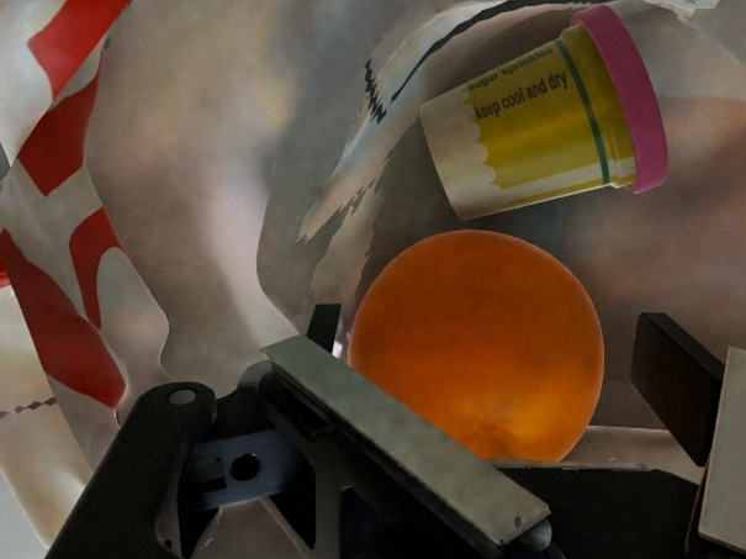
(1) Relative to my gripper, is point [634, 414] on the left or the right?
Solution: right
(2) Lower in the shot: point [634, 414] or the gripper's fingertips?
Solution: point [634, 414]
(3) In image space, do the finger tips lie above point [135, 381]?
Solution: yes
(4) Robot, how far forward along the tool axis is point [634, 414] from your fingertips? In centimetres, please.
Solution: 2.0 centimetres
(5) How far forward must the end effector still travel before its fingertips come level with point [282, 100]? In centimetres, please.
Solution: 3.0 centimetres
